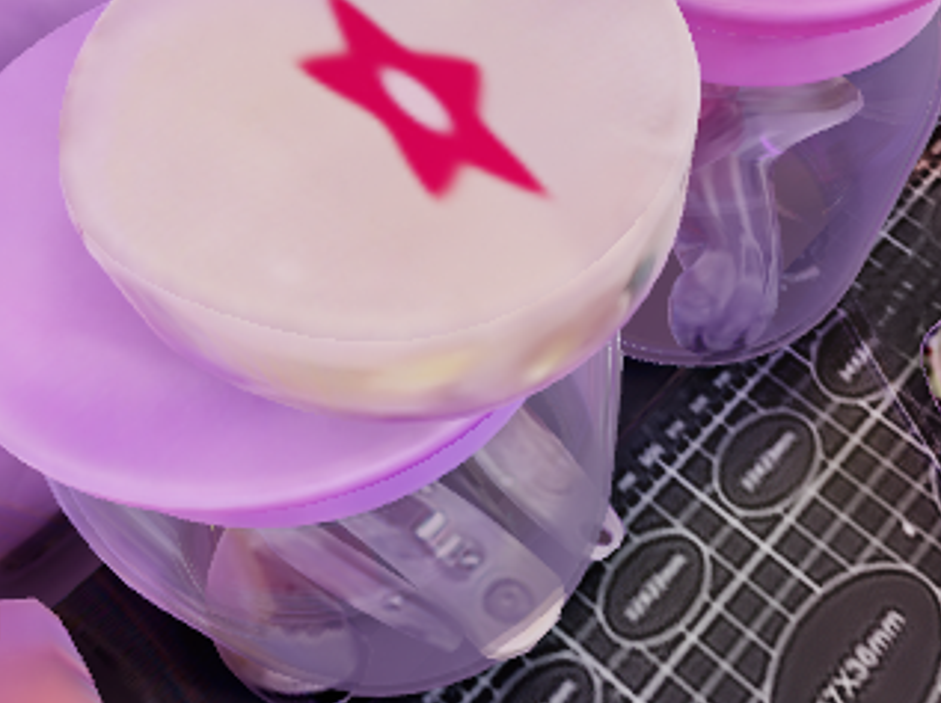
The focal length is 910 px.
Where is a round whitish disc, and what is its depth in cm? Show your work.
Position in the image: (292, 212)
Edges: (65, 90), (685, 199)
Apparent size = √((685 − 65)² + (199 − 90)²) = 630 px
Actual size ≈ 7.3 cm
Distance from the camera = focal length × actual size ÷ apparent size = 910 × 7.3 ÷ 630 = 10.5 cm
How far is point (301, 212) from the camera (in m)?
0.099
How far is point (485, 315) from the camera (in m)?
0.095
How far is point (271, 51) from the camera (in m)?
0.109
